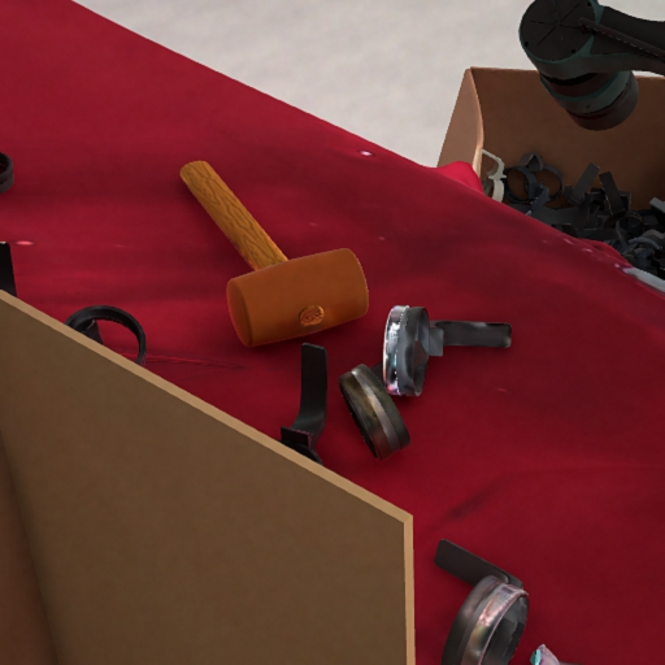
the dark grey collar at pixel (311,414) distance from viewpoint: 103.1 centimetres
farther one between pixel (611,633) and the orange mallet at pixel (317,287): the orange mallet at pixel (317,287)
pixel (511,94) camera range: 232.3 centimetres
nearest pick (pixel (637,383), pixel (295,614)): pixel (295,614)
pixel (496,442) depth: 103.4 centimetres
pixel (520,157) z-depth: 239.2 centimetres
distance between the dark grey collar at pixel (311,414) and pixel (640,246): 128.0 centimetres
